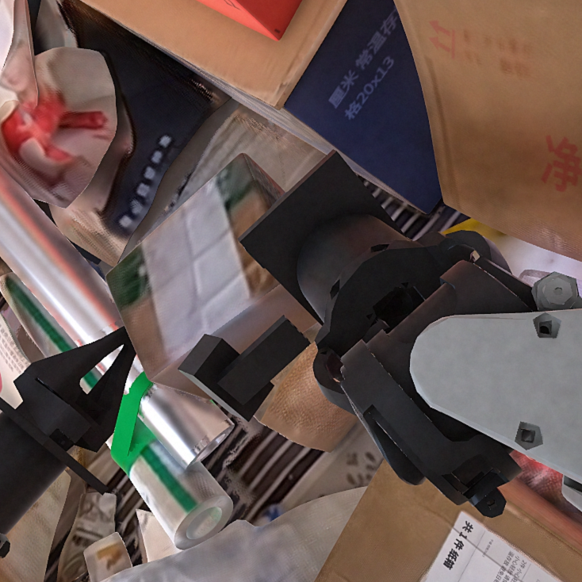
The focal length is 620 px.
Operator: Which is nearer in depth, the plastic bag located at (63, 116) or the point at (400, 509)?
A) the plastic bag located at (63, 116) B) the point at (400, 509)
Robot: B)
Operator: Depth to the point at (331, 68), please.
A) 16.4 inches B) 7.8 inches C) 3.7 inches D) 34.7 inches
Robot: A)
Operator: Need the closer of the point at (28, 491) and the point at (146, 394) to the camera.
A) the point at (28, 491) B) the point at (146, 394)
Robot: A)
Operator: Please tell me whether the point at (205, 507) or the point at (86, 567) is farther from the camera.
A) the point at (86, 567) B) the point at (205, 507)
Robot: A)
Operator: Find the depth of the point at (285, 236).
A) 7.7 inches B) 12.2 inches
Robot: B)
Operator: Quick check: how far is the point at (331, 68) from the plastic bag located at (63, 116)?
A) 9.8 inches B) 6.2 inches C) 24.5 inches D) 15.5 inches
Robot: D)
